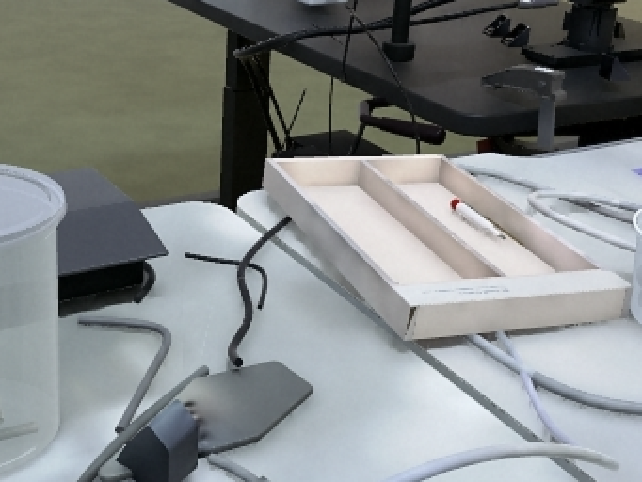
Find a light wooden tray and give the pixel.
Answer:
(400, 275)

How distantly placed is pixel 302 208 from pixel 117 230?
6.66 inches

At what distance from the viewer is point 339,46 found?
4.462 ft

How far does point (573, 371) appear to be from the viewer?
2.144 ft

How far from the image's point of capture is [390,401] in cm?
60.6

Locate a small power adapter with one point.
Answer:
[147,456]

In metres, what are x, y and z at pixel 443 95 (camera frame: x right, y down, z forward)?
(0.146, -0.174, 1.168)

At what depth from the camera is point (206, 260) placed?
0.760m

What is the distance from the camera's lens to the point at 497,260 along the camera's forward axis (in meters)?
0.792

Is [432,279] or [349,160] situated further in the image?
[349,160]

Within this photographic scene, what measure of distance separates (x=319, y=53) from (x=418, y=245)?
0.584 m

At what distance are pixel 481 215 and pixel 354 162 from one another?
4.98 inches

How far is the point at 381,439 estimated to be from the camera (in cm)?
57.0

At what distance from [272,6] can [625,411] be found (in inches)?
44.06

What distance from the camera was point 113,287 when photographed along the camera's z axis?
704 mm

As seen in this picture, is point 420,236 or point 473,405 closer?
point 473,405

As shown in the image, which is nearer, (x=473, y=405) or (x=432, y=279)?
(x=473, y=405)

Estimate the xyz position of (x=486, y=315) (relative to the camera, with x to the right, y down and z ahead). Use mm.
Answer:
(112, 50, 670)

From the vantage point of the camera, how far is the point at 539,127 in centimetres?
115.2
